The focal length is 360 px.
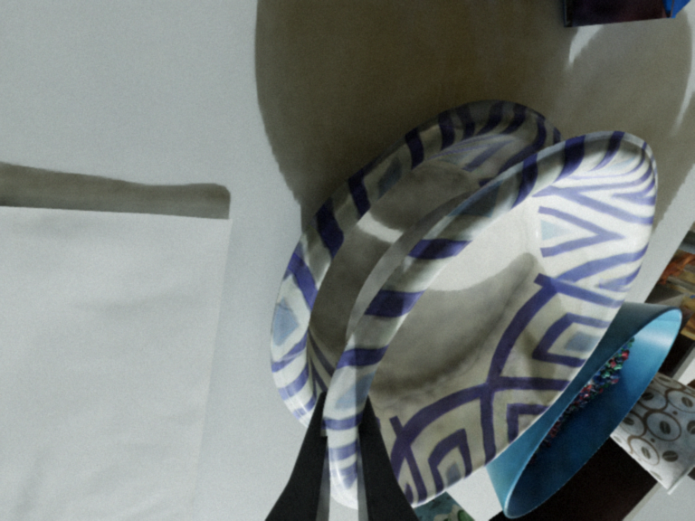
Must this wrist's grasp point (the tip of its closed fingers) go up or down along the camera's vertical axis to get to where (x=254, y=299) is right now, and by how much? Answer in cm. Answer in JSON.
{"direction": "up", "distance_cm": 2.7}

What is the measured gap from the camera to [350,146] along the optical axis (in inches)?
5.14

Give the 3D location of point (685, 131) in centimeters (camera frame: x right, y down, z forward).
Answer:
(25.6, -9.8, 27.6)

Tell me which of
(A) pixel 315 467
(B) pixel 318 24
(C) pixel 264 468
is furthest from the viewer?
(C) pixel 264 468

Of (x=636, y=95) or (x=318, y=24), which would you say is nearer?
(x=318, y=24)

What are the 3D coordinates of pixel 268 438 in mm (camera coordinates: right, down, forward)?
(-39, 87, 179)

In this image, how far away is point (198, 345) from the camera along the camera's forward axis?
13.0cm

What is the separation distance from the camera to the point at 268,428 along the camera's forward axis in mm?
175

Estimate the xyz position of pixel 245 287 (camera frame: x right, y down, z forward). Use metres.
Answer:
(-0.037, 0.010, 0.134)

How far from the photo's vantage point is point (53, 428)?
0.381 feet

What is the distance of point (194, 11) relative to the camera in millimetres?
90

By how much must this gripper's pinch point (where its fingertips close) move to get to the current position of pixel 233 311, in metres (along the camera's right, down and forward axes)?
(-0.042, -0.023, 0.031)

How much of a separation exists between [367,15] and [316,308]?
4.23 inches

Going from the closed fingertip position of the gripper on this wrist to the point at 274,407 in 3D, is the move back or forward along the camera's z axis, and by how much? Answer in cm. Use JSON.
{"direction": "forward", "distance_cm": 6.7}

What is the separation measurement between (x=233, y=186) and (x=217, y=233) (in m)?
0.016

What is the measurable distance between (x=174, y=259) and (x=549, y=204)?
135mm

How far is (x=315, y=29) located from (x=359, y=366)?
0.315 feet

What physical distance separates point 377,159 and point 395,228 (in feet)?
0.209

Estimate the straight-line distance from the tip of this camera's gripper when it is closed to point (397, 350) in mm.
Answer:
47

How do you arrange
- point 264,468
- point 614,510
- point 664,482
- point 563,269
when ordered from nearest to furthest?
1. point 563,269
2. point 264,468
3. point 664,482
4. point 614,510

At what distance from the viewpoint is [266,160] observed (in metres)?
0.117

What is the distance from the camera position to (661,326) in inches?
10.13

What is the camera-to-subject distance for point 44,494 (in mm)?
125

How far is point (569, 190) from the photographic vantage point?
0.125 meters

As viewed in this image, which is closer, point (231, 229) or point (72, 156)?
point (72, 156)

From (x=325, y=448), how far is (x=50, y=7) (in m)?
0.114
